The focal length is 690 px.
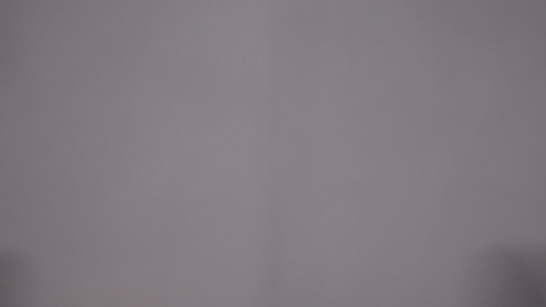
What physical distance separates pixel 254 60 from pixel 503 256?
0.210 feet

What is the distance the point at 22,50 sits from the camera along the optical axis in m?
0.15

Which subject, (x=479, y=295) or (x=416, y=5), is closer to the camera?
(x=479, y=295)

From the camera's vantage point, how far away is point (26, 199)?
5.30 inches

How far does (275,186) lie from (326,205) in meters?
0.01

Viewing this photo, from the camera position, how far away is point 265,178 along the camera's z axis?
0.14 m

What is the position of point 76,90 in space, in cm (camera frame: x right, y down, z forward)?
(-4.1, -1.3, 14.6)

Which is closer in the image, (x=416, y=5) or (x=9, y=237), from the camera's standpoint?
(x=9, y=237)

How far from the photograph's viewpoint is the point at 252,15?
15.4cm

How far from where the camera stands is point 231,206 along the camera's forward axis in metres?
0.13

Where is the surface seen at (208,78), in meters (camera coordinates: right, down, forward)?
(-0.014, -0.016, 0.146)

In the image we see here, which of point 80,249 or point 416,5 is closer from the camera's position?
point 80,249

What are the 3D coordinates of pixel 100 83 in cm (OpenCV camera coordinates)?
(-3.7, -1.5, 14.6)

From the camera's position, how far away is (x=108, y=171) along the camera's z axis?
13.7 cm

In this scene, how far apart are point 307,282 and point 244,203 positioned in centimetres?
2.0

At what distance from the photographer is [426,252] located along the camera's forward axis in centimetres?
12.8

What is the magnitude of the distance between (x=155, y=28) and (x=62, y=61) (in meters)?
0.02

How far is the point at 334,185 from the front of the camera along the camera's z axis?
0.441 ft

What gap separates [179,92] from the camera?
0.14 metres

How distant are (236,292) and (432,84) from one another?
2.31 inches

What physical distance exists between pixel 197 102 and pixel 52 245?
0.04 meters
